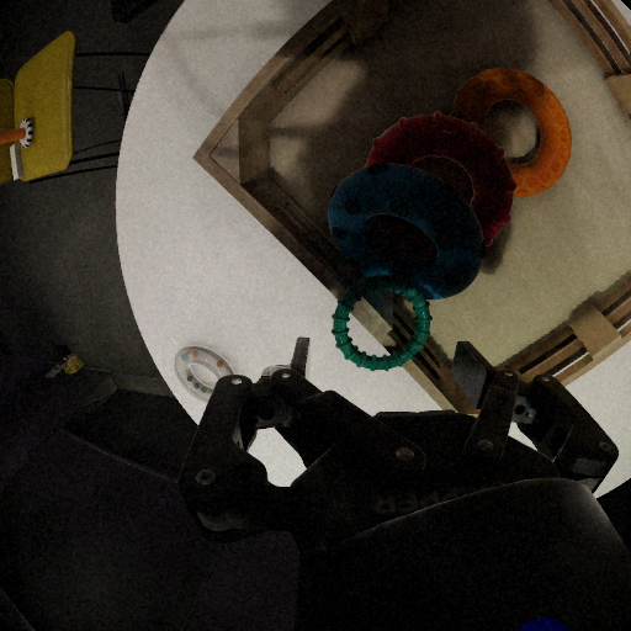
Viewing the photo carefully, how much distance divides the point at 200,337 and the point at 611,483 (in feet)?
2.36

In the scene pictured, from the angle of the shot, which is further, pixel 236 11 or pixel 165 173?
pixel 165 173

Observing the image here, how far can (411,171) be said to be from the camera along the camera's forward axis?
0.414ft

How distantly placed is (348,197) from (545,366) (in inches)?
8.19

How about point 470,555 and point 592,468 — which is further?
point 592,468

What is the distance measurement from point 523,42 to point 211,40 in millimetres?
229

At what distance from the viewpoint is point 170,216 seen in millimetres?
244

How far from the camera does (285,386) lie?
108 millimetres

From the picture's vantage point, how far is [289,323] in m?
0.27

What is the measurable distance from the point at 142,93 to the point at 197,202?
0.12 meters

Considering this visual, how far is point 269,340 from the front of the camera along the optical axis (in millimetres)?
288

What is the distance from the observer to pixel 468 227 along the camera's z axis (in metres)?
0.13

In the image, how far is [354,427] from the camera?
0.08 metres

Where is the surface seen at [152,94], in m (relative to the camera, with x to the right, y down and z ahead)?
(-0.142, -0.193, 0.187)

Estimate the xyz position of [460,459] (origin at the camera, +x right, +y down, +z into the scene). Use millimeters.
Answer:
(42, 42, 75)

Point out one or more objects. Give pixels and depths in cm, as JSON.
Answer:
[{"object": "stacking post", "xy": [26, 134], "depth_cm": 51.9}, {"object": "red ring", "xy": [492, 179], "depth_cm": 13.0}, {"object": "clear ring", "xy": [195, 391], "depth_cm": 33.1}, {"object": "orange ring", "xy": [549, 107], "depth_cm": 11.5}, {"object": "blue ring", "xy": [439, 218], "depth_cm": 12.5}, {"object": "yellow chair", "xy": [52, 113], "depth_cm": 49.6}]

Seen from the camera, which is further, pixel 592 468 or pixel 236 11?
pixel 236 11

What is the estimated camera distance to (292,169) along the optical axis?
7.88 inches
